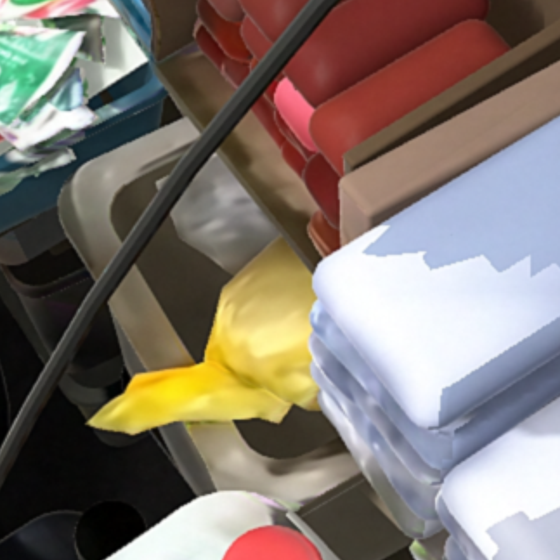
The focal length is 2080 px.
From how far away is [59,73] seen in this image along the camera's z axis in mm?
1528

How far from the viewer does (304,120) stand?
1.250 metres

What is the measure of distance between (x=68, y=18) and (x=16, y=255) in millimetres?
330

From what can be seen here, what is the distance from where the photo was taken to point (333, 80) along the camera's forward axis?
121.1cm

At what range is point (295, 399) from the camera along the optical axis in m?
1.400

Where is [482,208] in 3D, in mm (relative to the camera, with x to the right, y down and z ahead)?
(110, -39, 1135)

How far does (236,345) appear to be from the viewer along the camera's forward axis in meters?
1.428

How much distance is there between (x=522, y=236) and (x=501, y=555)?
171 mm

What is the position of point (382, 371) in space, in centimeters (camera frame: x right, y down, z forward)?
(5.4, 4.9, 110.8)

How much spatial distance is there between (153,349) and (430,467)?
1.119 ft

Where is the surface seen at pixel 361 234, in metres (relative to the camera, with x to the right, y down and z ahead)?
(0.046, -0.026, 1.178)

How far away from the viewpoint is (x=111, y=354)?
2072 millimetres

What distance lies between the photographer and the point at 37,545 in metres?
1.836

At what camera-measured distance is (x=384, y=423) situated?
3.861 ft

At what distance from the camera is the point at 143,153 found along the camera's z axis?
1.530 m
